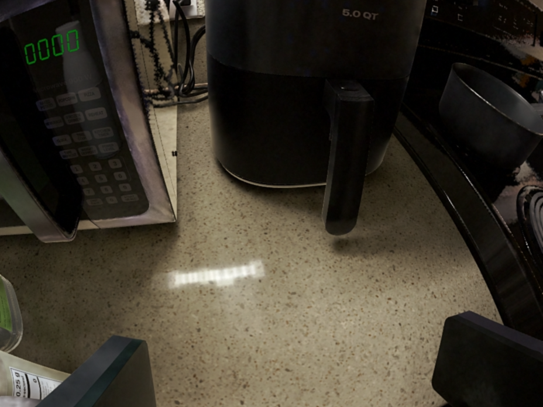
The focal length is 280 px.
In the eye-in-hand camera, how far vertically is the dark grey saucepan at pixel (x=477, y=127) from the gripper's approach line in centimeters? up 14.3 cm
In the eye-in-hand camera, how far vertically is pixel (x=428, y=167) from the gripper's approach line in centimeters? up 9.7 cm
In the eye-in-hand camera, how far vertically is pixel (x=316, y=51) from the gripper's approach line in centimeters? up 17.5 cm
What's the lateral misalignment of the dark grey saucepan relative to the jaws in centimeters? right 30.8 cm
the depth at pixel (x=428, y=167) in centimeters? approximately 36.7 cm
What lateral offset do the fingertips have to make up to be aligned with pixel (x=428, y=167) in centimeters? right 26.8 cm
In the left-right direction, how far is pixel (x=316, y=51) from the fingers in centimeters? right 5.1 cm
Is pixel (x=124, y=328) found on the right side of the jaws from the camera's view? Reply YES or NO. NO
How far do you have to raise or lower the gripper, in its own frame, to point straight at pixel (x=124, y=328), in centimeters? down 8.3 cm
